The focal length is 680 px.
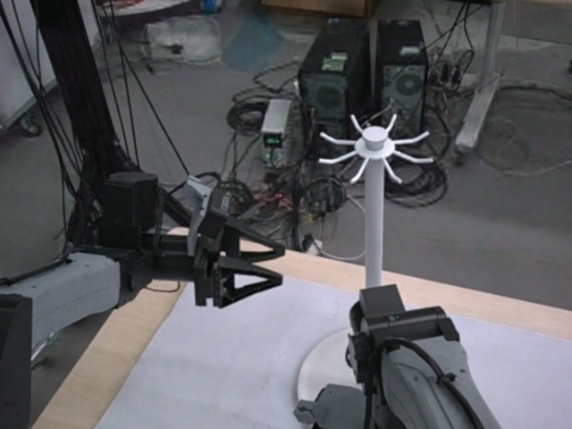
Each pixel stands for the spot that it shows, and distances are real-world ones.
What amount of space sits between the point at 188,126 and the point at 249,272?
1.879 m

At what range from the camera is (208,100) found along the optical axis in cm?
272.1

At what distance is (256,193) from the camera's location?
2.275m

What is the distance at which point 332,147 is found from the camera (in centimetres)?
231.5

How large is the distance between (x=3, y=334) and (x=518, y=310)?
80.1 centimetres

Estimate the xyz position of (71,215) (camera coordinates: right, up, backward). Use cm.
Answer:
(-61.1, -0.4, -193.8)

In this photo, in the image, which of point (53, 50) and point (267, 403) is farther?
point (53, 50)

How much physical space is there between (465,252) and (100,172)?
110.5cm

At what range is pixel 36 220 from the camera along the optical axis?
2.251 m

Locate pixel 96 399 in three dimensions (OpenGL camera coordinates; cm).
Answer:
(-27.6, -27.0, -99.2)

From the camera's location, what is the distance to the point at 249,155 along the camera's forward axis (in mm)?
2421

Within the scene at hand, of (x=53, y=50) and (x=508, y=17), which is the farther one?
(x=508, y=17)

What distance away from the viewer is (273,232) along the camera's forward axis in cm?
212.9

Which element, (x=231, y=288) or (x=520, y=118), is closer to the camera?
(x=231, y=288)

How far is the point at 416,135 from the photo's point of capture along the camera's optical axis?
2.362 metres

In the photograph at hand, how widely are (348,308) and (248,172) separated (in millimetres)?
1352

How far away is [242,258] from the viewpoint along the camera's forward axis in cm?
85.7

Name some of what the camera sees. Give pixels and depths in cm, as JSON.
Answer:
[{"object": "white hook stand", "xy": [383, 147], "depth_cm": 67.2}]
